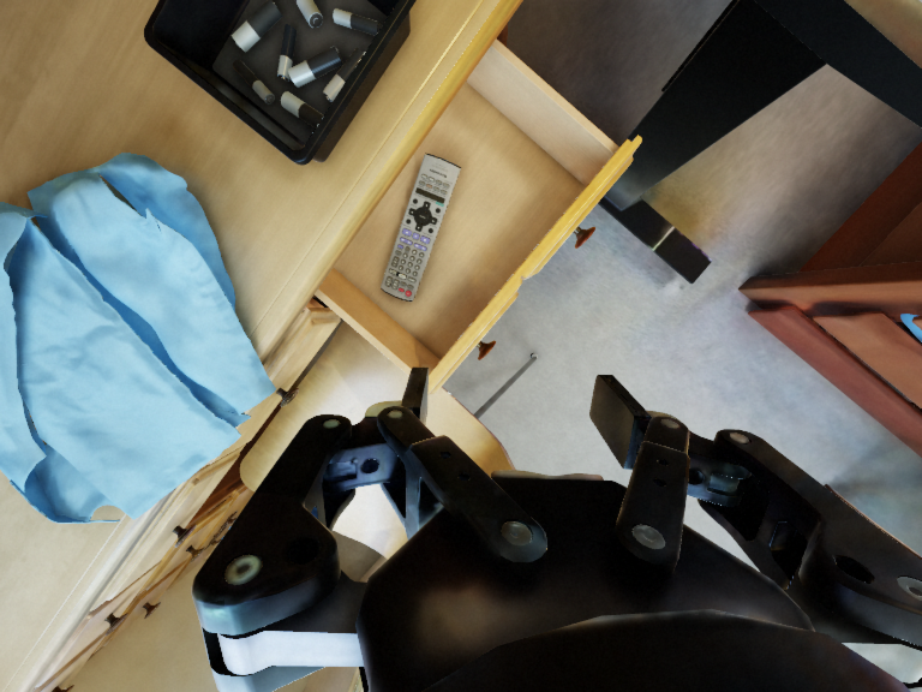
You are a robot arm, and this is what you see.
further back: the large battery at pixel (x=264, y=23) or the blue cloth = the blue cloth
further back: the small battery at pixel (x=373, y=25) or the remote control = the remote control
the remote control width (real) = 5.1 centimetres
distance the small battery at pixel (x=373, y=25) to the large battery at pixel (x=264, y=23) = 10.1 centimetres
